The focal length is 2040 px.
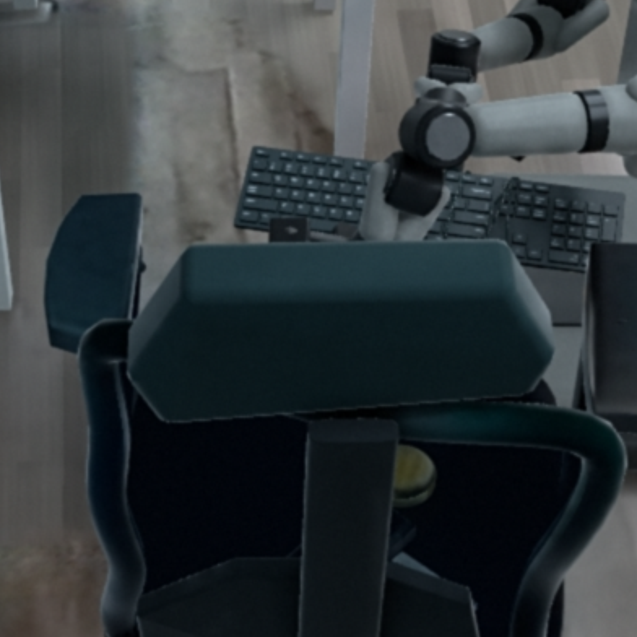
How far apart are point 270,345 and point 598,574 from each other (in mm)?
1321

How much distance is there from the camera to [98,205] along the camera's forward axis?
2.221 metres

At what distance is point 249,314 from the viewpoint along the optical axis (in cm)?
159.0

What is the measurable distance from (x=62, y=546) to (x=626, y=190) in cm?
98.3

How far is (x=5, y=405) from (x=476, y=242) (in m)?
1.499

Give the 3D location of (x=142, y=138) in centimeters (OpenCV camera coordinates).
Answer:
(-29.3, -29.8, 340.1)

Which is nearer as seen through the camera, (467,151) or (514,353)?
(514,353)

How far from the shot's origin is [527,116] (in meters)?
2.022

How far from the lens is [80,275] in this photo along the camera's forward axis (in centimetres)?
214.8

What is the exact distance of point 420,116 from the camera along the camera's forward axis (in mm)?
1996

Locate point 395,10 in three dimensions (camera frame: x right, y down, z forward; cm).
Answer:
(13.8, -54.9, 364.8)

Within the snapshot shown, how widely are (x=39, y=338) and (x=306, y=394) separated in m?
1.485

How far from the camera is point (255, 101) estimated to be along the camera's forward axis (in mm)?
3472

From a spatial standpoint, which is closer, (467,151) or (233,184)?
(467,151)

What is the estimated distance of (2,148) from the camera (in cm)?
337.5

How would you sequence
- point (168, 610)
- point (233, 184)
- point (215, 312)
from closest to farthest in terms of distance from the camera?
point (215, 312)
point (168, 610)
point (233, 184)

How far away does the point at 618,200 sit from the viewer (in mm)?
2382
